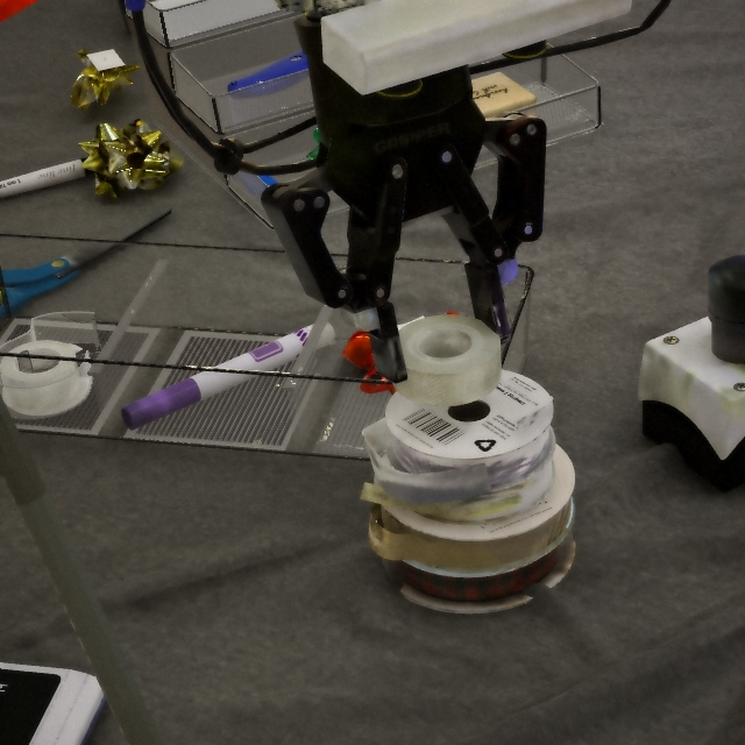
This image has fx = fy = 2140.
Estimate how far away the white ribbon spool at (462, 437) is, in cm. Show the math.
True span ≈ 8.9 cm
Edge pixels: (370, 456), (551, 420)
Span in pixels = √((551 - 370)² + (456 - 420)²) = 185 px
Depth = focal length × true span / span in pixels = 2140 × 8.9 / 185 = 103.0 cm
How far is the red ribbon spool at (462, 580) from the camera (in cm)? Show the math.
True span ≈ 8.7 cm
Edge pixels: (398, 590), (571, 565)
Span in pixels = √((571 - 398)² + (590 - 565)²) = 175 px
Depth = focal length × true span / span in pixels = 2140 × 8.7 / 175 = 106.4 cm
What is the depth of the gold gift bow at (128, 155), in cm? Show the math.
True span ≈ 6.5 cm
Edge pixels: (82, 167), (172, 145)
Span in pixels = √((172 - 82)² + (167 - 145)²) = 93 px
Depth = focal length × true span / span in pixels = 2140 × 6.5 / 93 = 149.6 cm
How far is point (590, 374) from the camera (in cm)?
121.6
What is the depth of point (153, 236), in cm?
138.9
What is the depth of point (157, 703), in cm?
100.9
